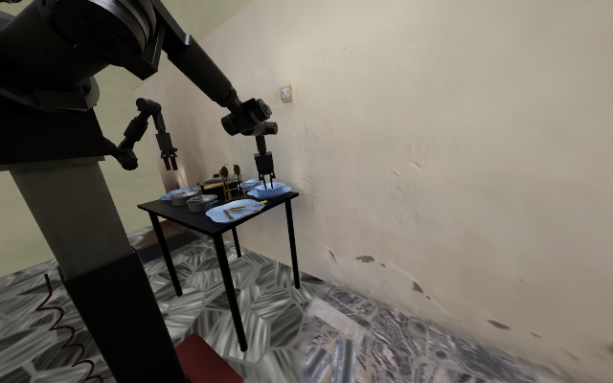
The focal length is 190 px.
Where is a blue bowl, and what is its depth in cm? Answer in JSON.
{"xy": [277, 186], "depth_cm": 125.4}
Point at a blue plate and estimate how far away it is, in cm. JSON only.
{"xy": [214, 214], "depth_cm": 91.4}
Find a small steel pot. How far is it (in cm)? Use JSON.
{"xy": [201, 208], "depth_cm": 97.2}
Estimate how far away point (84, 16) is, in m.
0.24
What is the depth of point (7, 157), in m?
0.36
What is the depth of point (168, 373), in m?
0.72
